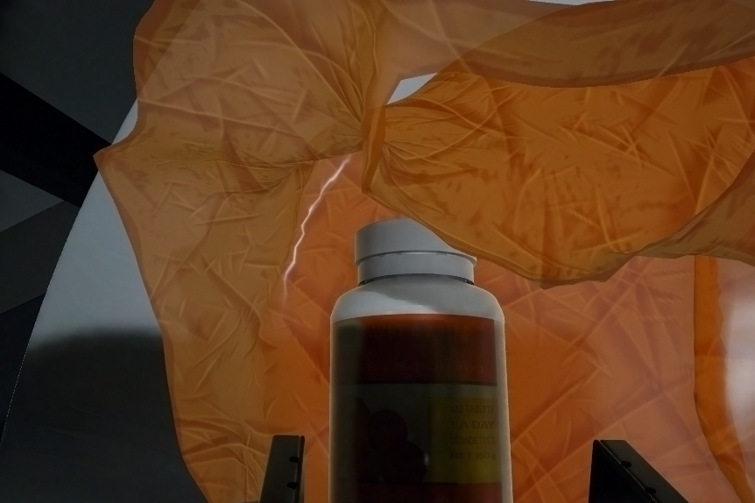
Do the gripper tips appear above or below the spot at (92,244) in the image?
below

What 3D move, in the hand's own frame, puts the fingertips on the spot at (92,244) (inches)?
left by 5.1 inches, up by 1.2 inches, forward by 5.9 inches

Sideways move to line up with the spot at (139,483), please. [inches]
left by 4.0 inches

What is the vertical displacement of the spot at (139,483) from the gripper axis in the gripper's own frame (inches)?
down by 2.2 inches

